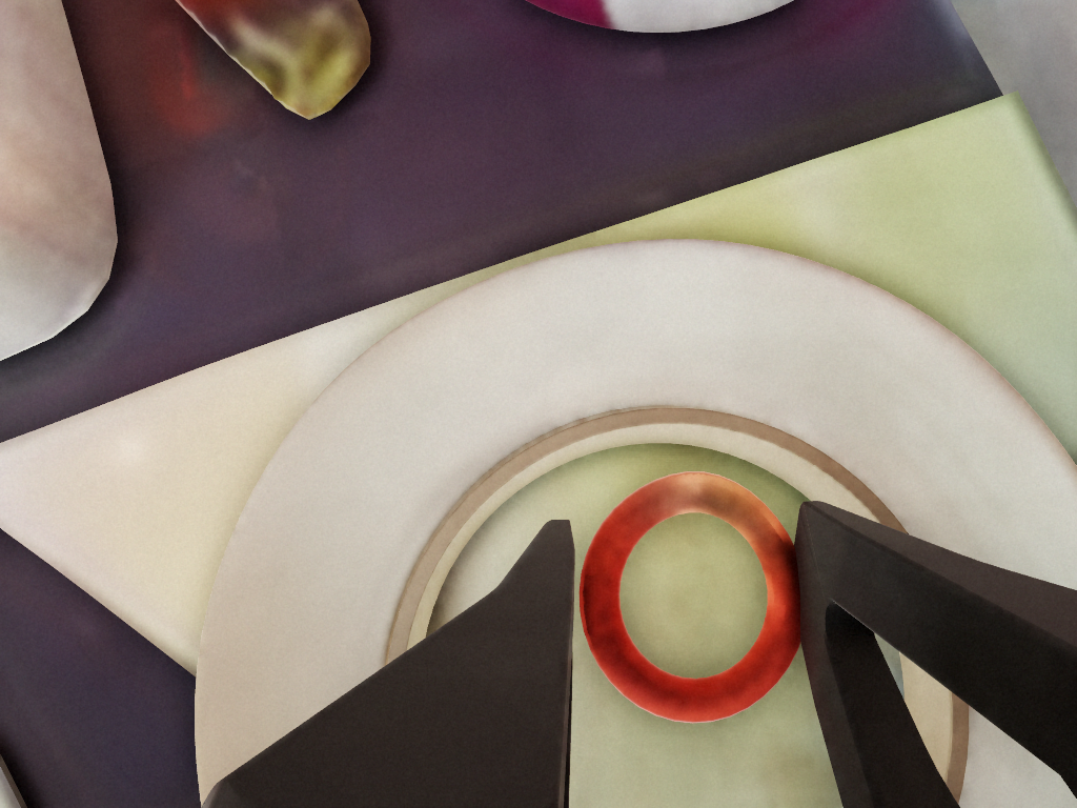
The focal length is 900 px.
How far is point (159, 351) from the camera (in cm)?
16.8
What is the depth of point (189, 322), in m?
0.169
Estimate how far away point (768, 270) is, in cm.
14.4
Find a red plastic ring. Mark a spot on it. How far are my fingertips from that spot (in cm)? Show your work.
Where the fingertips would meet: at (680, 553), depth: about 12.2 cm
Red plastic ring: at (761, 531), depth: about 12.1 cm
Forward = object depth - fingertip depth = 12.1 - 12.2 = -0.1 cm
Right of the fingertips: about 1.1 cm
Down from the fingertips: about -0.3 cm
Distance = sqrt(forward^2 + right^2 + down^2) = sqrt((-0.1)^2 + 1.1^2 + (-0.3)^2) = 1.1 cm
